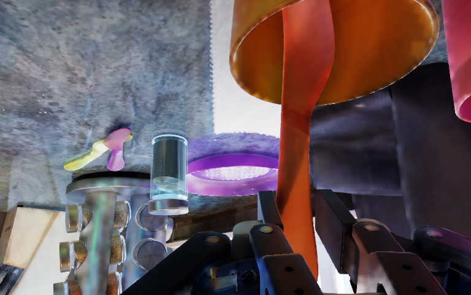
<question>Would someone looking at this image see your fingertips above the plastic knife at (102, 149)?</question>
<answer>No</answer>
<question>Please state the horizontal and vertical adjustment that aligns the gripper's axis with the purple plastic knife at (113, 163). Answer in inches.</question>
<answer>Left 7.4 in, down 3.0 in</answer>
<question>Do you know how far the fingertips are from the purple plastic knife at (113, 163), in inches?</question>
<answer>14.8 in</answer>
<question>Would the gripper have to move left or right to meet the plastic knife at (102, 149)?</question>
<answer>Left</answer>
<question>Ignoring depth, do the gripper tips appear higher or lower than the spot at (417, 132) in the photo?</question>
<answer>Lower</answer>
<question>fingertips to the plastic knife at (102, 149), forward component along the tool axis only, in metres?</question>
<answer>0.288 m</answer>
